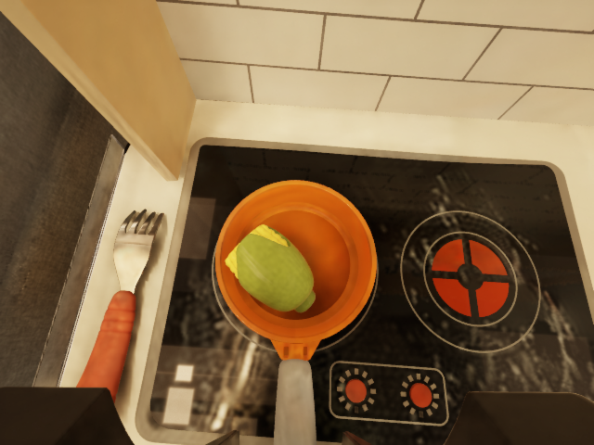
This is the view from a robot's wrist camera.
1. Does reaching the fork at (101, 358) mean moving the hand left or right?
left
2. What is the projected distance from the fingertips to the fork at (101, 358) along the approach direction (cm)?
2.7 centimetres
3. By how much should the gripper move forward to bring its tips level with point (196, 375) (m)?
0.029 metres
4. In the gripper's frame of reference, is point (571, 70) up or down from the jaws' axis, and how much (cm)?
18.5 centimetres up
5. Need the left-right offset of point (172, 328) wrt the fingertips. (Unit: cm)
7.1 centimetres to the left
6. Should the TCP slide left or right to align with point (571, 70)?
right
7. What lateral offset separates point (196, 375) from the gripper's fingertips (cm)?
5.4 centimetres to the left
